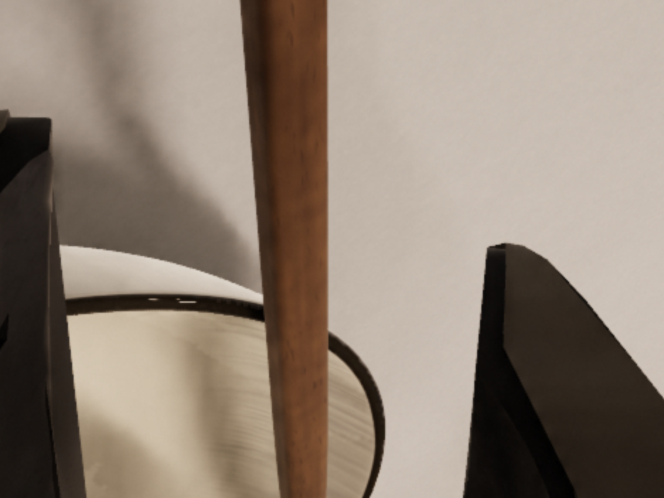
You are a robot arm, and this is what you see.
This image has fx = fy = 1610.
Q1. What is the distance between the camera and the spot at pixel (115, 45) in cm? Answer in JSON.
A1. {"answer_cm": 19}

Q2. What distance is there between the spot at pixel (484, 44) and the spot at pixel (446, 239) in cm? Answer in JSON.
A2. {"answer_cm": 5}

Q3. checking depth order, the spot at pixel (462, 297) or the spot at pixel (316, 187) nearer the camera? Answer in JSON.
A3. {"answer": "spot at pixel (316, 187)"}

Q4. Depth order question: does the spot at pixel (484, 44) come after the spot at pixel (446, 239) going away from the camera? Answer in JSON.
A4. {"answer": false}

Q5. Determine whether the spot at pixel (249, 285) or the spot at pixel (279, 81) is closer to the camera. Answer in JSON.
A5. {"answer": "spot at pixel (279, 81)"}

